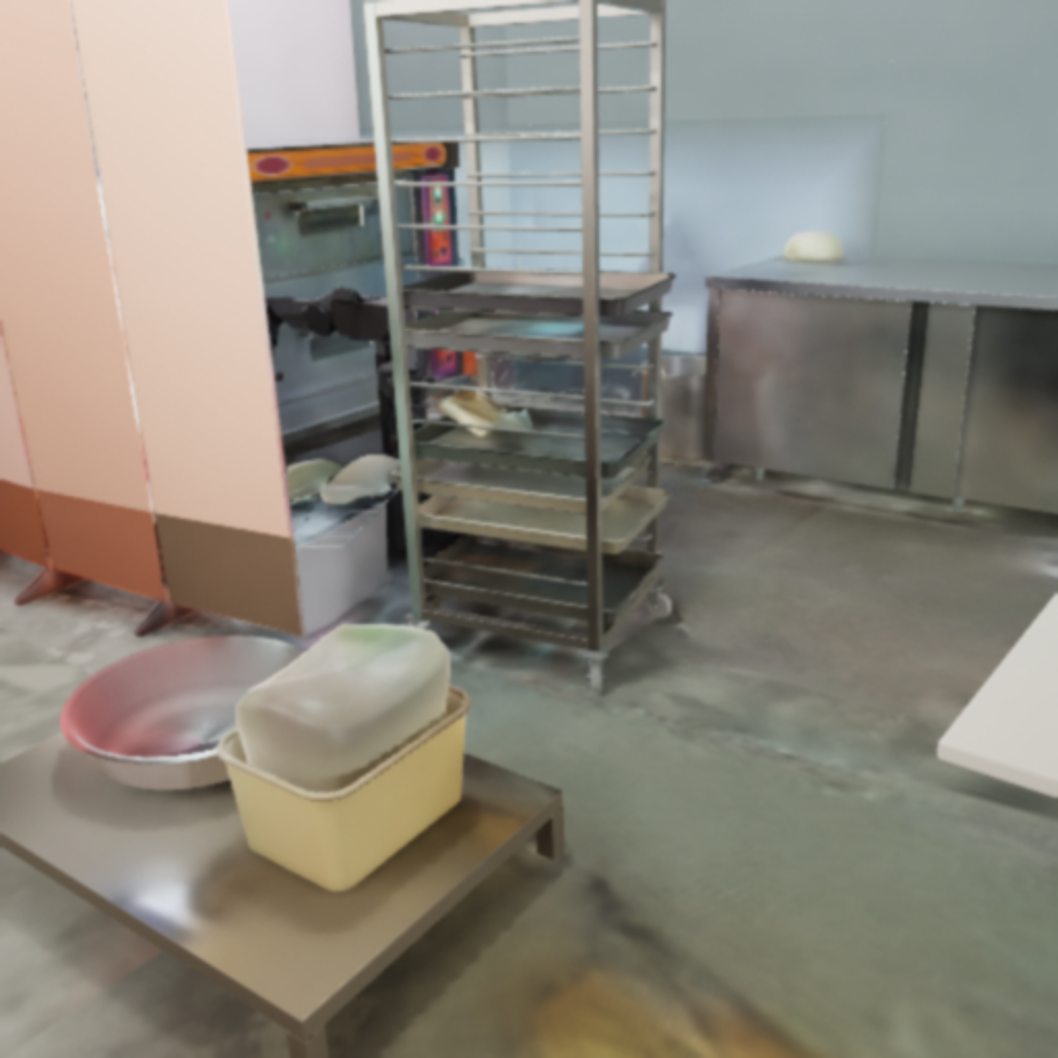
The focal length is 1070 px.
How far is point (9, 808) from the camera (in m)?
2.059
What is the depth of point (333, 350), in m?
4.433
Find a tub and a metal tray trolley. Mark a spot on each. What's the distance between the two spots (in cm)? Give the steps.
Tub: at (323, 852), depth: about 177.6 cm
Metal tray trolley: at (468, 46), depth: about 232.7 cm
Difference in the image plane: about 159.2 cm
Depth difference = 232.7 - 177.6 = 55.1 cm
Distance = sqrt(difference in the image plane^2 + depth difference^2) = sqrt(159.2^2 + 55.1^2) = 168.5 cm
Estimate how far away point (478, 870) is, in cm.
186.5
